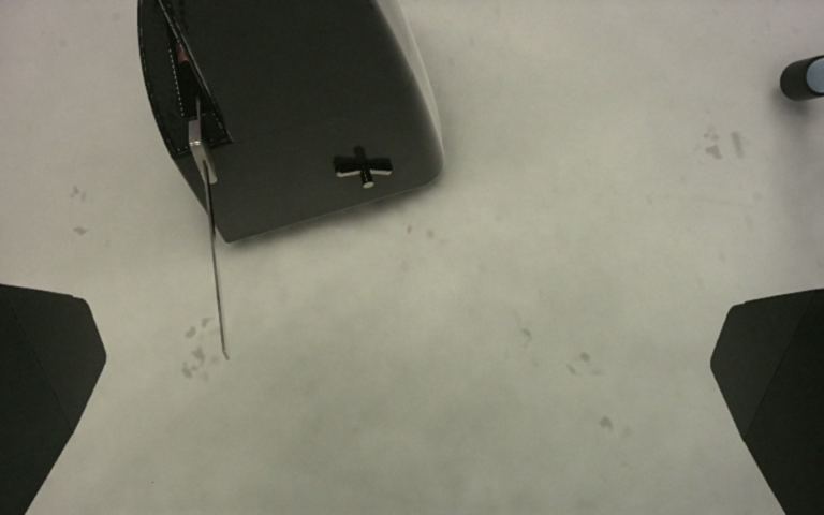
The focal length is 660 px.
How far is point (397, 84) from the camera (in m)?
0.22
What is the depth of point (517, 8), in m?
0.31
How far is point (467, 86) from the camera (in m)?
0.30
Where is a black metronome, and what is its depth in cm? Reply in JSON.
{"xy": [236, 111], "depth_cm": 20.9}
